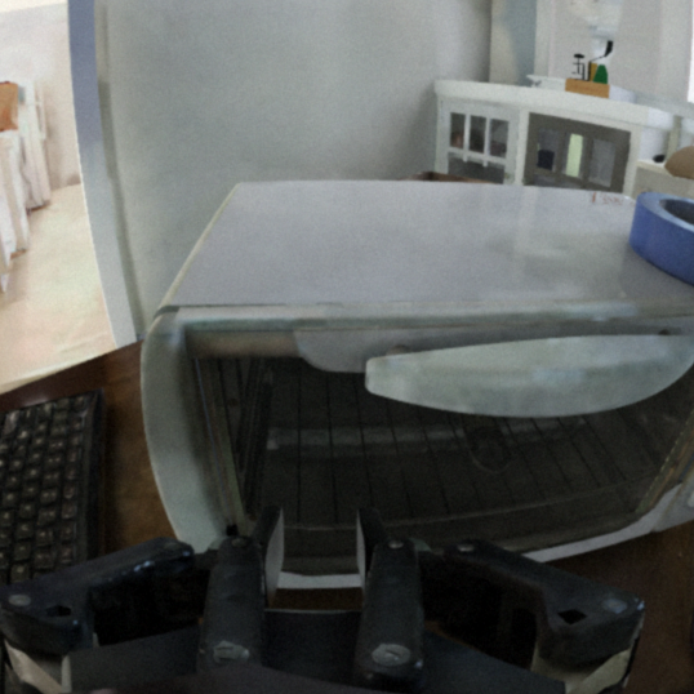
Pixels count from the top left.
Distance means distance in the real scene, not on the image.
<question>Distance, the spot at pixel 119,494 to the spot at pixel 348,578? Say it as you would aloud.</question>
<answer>one hundred ninety-six millimetres</answer>
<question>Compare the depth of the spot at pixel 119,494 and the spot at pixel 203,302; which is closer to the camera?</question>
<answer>the spot at pixel 203,302</answer>
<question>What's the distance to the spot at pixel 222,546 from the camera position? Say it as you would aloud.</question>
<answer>one hundred fourteen millimetres</answer>
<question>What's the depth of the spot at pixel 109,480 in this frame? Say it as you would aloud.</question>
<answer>three hundred thirty-one millimetres</answer>
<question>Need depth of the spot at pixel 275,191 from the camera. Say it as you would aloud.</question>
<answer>three hundred millimetres</answer>
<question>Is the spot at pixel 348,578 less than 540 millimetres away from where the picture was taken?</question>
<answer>yep</answer>
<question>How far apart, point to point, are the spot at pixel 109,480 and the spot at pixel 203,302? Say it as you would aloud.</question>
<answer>two hundred fifty-three millimetres</answer>
